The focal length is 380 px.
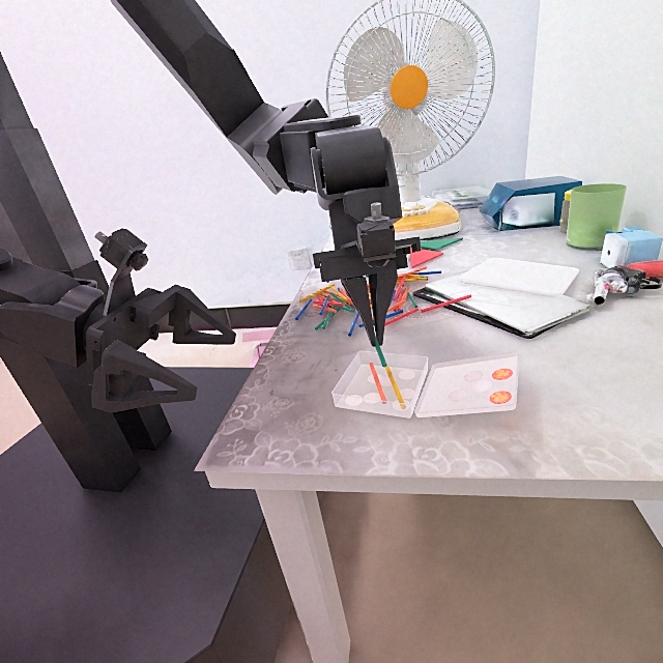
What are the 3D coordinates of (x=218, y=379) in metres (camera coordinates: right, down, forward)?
(-0.267, 0.113, 0.898)

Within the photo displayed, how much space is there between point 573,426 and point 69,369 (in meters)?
0.620

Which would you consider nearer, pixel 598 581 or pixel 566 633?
pixel 566 633

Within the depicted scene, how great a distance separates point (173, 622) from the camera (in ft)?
1.444

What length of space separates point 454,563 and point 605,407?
497 millimetres

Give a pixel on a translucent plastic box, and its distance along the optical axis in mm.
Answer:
[444,397], 367 mm

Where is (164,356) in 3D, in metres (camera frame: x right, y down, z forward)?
(-0.699, 0.106, 1.593)

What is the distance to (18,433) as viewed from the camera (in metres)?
1.251

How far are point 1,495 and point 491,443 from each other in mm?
806

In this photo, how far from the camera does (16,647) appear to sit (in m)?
0.440

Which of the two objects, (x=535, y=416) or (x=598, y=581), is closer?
(x=535, y=416)

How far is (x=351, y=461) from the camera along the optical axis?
0.330 meters

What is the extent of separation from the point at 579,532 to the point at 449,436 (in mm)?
585

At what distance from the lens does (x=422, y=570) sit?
27.17 inches

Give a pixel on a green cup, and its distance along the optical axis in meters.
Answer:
(583, 225), 0.678 meters

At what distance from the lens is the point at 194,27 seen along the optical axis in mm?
520

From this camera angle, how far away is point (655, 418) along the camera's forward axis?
32.5cm

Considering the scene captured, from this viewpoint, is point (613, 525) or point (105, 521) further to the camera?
point (613, 525)

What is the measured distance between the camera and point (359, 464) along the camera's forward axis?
326 millimetres
